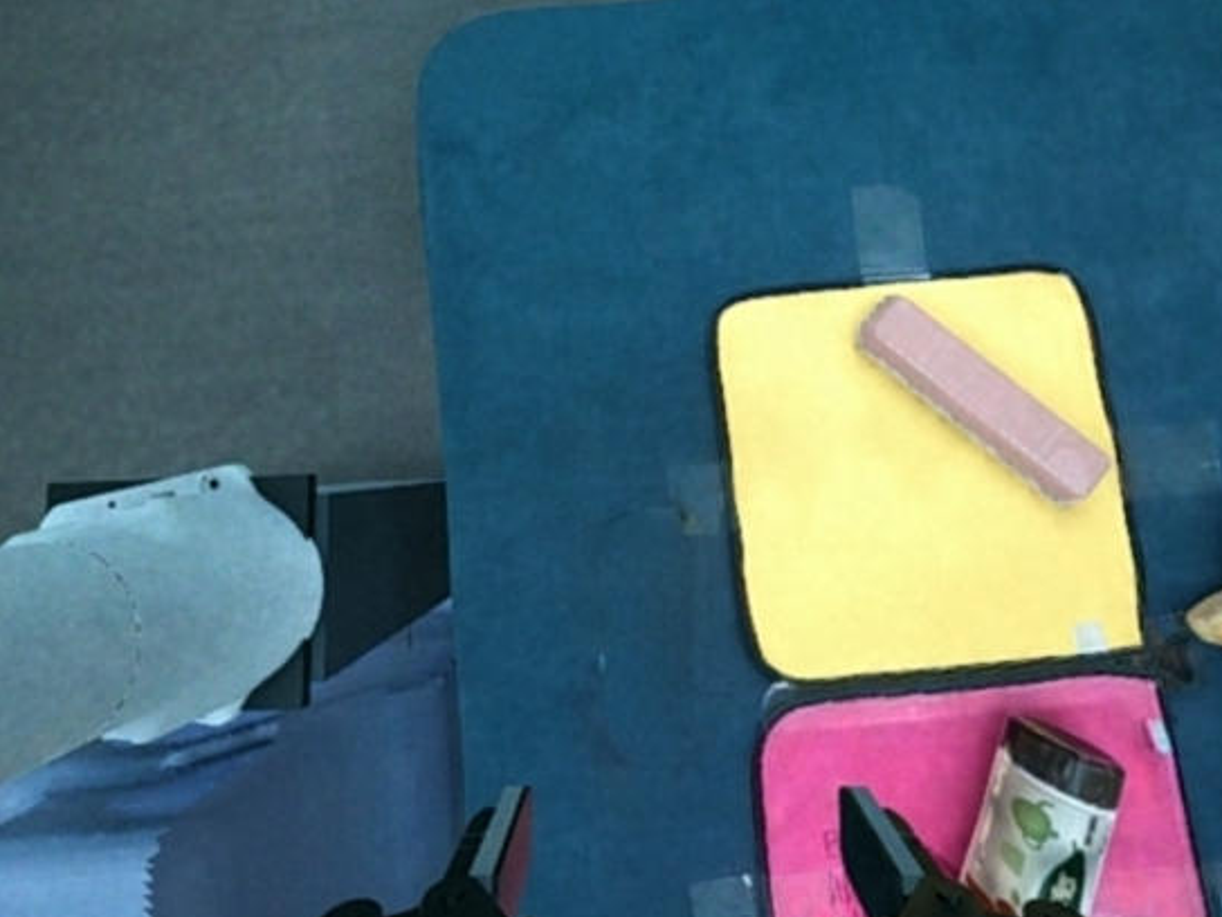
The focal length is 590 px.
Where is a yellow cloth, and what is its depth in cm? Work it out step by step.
Position in the image: (834, 598)
Opposite edges: (904, 191), (1002, 662)
Span in pixels = √((1002 - 904)² + (662 - 191)²) = 481 px
Actual span ≈ 36.3 cm
Depth = focal length × actual span / span in pixels = 590 × 36.3 / 481 = 44.5 cm
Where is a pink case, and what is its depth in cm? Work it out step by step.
Position in the image: (1043, 459)
Opposite edges: (869, 312), (1093, 489)
Span in pixels = √((1093 - 869)² + (489 - 312)²) = 285 px
Actual span ≈ 19.7 cm
Depth = focal length × actual span / span in pixels = 590 × 19.7 / 285 = 40.8 cm
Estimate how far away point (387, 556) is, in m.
0.551
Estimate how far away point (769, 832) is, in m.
0.417
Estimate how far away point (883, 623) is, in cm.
43.1
